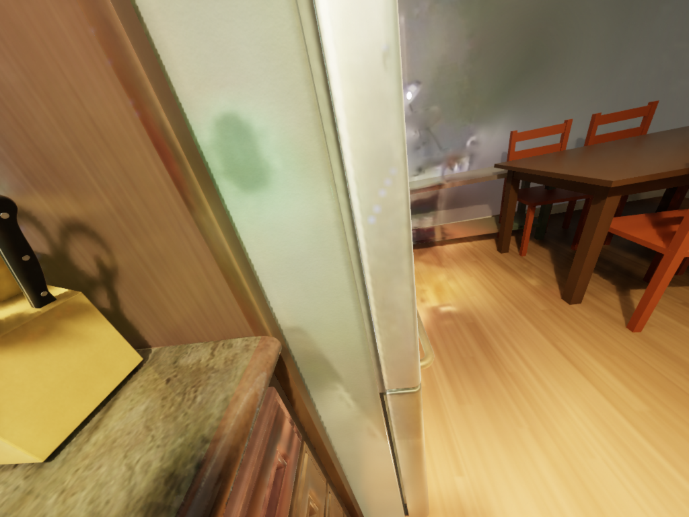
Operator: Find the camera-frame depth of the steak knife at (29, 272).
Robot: 0.19 m.
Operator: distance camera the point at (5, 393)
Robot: 0.18 m.
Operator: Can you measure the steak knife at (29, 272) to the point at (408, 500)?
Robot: 0.90 m.
